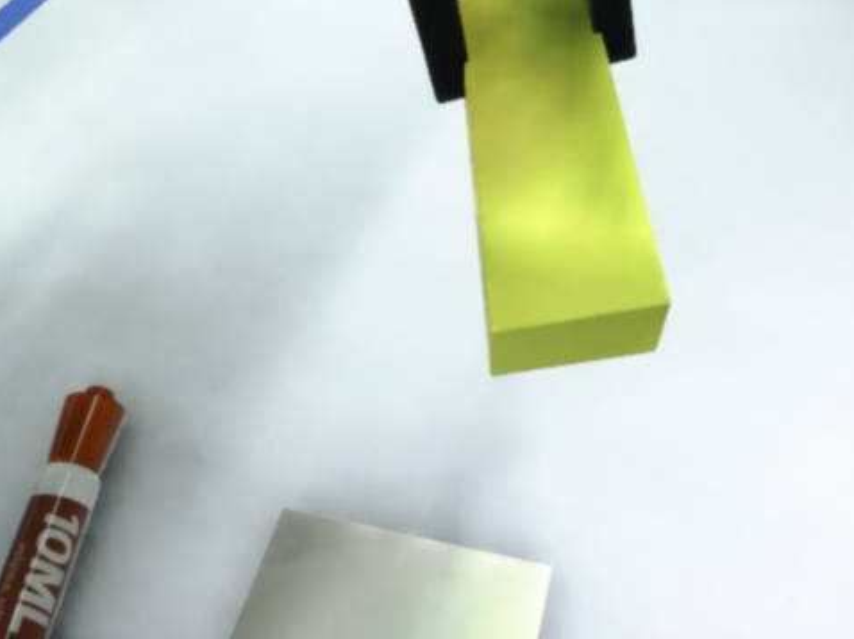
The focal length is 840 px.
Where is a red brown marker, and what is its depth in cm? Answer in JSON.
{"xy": [18, 582], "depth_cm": 22.3}
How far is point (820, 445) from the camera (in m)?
0.228
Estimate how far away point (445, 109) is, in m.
0.341
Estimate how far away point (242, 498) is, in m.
0.248
